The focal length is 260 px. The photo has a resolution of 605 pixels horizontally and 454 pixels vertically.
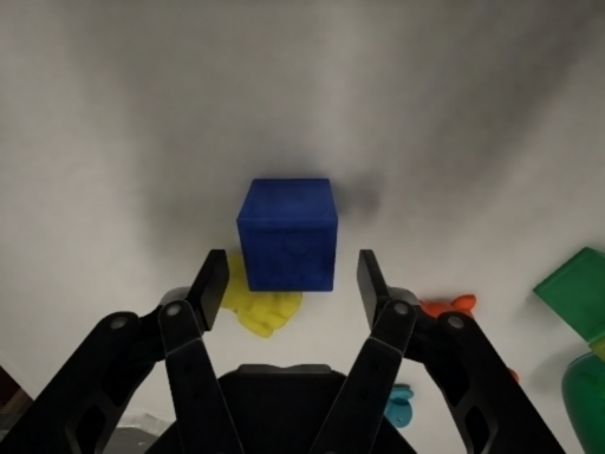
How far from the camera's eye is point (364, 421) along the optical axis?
2.52 inches

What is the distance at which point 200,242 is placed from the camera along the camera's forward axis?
207 millimetres

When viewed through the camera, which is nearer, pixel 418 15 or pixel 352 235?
pixel 418 15

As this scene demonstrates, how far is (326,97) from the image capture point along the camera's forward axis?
149 mm

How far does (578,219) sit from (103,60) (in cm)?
33.5

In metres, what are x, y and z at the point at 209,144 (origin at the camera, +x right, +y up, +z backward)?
(-0.059, 0.053, -0.164)

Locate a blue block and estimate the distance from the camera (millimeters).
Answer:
(285,232), 136 millimeters

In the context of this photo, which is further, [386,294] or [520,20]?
[520,20]

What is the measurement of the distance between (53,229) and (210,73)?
6.94 inches

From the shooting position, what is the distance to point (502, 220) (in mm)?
196

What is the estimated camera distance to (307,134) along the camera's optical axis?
16.1 cm

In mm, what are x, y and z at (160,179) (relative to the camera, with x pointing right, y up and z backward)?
(-98, 33, -177)

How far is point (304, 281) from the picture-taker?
0.157 meters

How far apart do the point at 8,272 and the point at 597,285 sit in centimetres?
48.2

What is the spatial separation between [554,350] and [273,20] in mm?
423

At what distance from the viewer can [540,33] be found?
0.438ft

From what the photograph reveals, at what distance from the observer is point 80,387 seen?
0.075 meters

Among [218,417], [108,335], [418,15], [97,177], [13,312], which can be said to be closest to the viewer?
[218,417]
